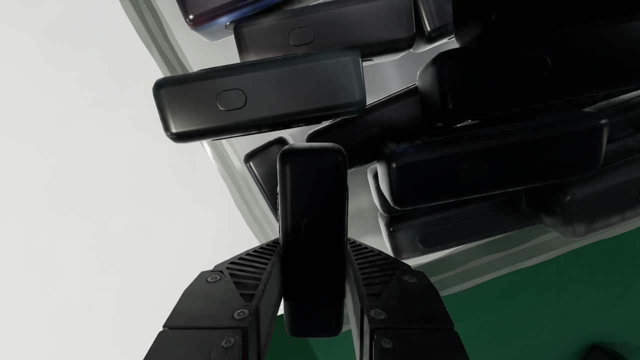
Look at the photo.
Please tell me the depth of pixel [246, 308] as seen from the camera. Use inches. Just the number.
3
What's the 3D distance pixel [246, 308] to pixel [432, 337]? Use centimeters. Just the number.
5
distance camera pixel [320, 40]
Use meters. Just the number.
0.13
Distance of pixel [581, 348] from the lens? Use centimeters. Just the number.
26
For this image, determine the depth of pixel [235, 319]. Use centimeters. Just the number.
7
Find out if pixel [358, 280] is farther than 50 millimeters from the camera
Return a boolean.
True
